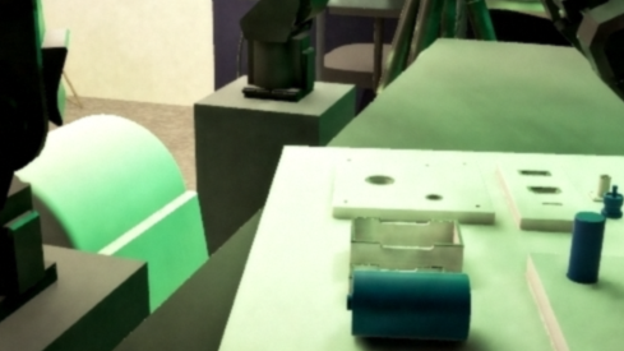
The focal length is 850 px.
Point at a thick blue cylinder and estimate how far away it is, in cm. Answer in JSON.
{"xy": [388, 310], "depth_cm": 41.4}
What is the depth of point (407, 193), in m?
0.601
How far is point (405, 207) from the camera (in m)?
0.575
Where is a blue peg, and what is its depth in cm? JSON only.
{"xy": [591, 230], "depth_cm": 44.9}
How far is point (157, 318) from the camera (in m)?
0.460
